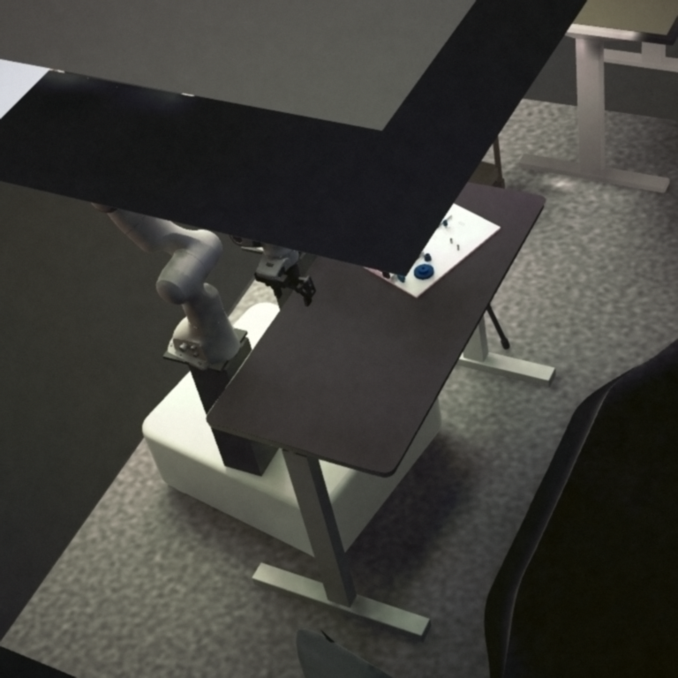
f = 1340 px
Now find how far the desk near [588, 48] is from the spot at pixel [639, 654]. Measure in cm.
The segment joining the spot at pixel [639, 654] and the desk near [588, 48] has a length of 233 cm.
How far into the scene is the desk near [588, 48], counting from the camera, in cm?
The distance between the lens and the desk near [588, 48] is 510 cm.
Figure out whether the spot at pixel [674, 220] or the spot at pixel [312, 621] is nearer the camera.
When the spot at pixel [312, 621] and the spot at pixel [674, 220] are compared by distance to the camera, the closer is the spot at pixel [312, 621].
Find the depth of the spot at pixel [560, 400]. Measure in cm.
From the viewpoint of this photo, the spot at pixel [560, 400] is 476 cm away.
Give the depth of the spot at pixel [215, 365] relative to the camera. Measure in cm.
From the lens, the spot at pixel [215, 365] is about 396 cm away.
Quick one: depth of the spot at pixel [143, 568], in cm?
Along the camera's viewing axis, the spot at pixel [143, 568] is 455 cm out.
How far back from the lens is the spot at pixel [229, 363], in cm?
In this image, the depth of the spot at pixel [229, 363] is roughly 397 cm.
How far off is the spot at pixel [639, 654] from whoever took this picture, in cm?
Measured from the camera, the spot at pixel [639, 654] is 402 cm away.
